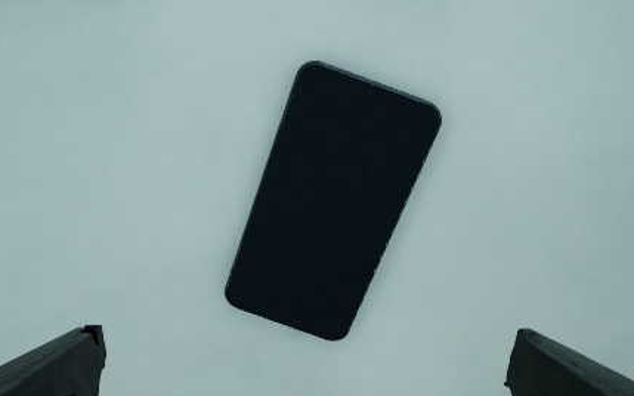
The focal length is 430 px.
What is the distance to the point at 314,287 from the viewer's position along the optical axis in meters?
0.25

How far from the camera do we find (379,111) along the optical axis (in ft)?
0.73

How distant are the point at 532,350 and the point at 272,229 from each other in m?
0.17

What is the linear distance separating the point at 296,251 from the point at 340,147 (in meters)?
0.07

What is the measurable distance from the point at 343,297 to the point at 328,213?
2.07 inches

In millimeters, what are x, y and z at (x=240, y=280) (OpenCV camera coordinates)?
(-45, 48, 254)

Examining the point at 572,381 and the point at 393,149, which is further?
the point at 393,149

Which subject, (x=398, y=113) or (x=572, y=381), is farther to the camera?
(x=398, y=113)

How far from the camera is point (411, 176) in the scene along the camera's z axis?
0.23m

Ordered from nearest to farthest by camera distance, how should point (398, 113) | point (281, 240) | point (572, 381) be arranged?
point (572, 381) < point (398, 113) < point (281, 240)

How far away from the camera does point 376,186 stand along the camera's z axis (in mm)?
233

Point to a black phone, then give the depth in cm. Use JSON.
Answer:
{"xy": [317, 229], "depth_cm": 24.2}

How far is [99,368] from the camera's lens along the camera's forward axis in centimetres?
9.4

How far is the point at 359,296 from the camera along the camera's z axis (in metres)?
0.25

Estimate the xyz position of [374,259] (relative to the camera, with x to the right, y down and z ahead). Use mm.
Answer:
(33, 35, 246)

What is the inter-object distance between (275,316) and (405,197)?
0.10 m

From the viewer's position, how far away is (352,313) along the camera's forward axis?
0.26 meters

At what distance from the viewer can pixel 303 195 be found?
236mm
